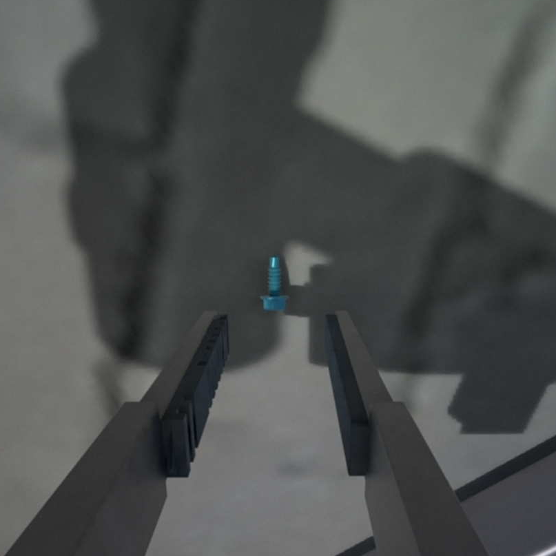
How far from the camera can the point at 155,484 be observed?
0.221 feet

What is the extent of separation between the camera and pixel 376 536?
0.062m

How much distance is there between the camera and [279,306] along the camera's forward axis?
0.149 meters

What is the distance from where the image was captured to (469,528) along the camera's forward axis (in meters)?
0.043

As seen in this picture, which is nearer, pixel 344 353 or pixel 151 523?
pixel 151 523

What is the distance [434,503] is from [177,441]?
0.044m

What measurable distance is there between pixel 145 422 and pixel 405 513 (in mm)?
40

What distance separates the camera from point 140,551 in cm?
6.0

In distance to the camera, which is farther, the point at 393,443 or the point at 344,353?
the point at 344,353

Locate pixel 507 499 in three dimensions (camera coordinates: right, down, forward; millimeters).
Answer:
(92, 90, 158)

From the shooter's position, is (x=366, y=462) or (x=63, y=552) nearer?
(x=63, y=552)

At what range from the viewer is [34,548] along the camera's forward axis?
43mm

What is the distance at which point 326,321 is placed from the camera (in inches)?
4.57

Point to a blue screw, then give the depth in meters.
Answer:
(274, 292), 0.151 meters

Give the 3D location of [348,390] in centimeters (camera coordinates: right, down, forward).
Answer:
(1.4, 2.3, 7.9)

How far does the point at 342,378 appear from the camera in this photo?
8.4 cm

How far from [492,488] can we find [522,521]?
1.8 centimetres
